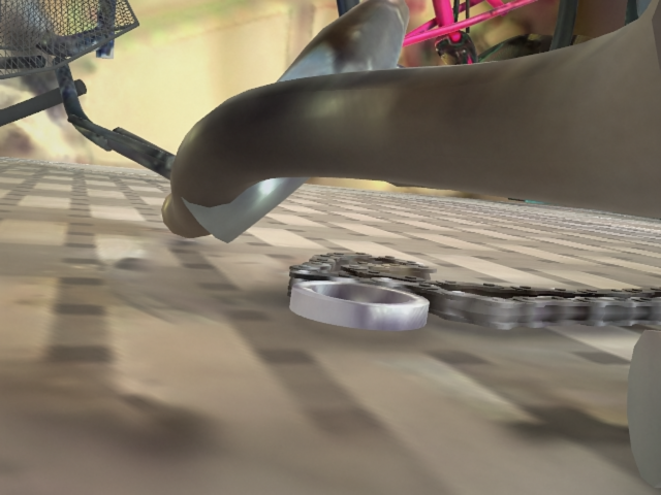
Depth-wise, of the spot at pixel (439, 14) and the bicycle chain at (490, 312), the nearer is the bicycle chain at (490, 312).
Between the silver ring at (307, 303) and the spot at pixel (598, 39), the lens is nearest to the spot at pixel (598, 39).
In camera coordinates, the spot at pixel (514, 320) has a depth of 0.220 metres.
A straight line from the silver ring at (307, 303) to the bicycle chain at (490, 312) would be 0.053 metres long.
